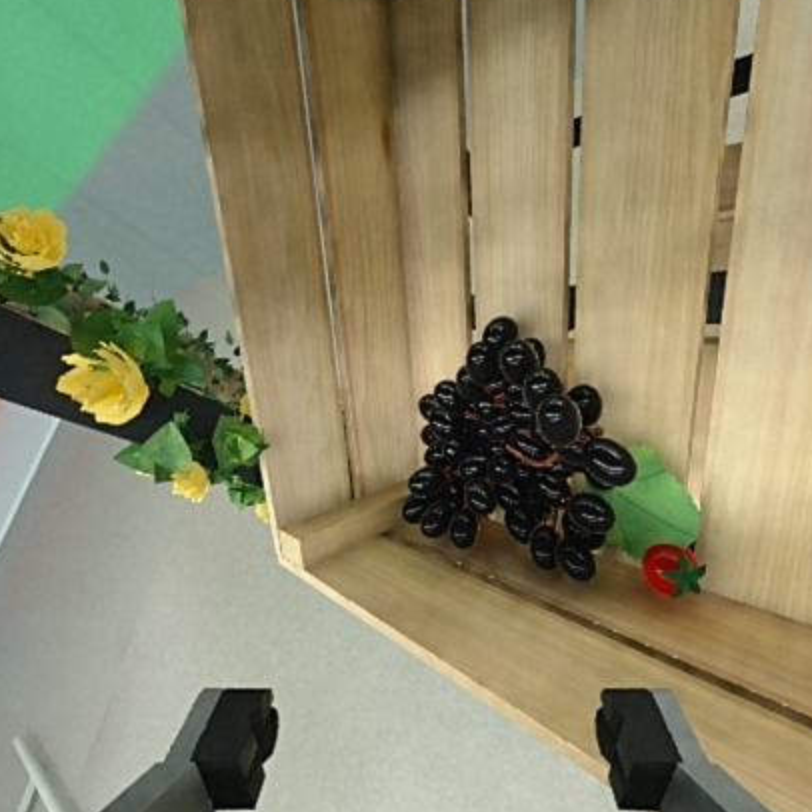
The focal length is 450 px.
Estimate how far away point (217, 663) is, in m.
1.74
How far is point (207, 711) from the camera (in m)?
0.10
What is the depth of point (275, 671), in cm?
153.5
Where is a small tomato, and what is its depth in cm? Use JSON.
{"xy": [665, 575], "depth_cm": 22.7}
